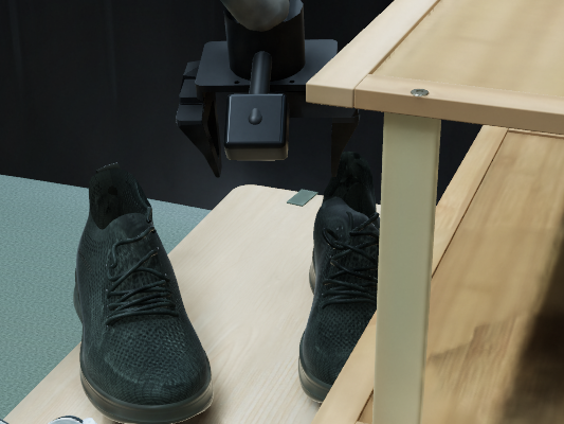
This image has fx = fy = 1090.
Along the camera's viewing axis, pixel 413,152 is 0.47 m out.
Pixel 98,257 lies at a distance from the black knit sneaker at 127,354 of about 0.12 m.
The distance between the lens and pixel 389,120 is 0.46 m.
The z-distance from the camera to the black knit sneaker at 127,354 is 0.86 m.
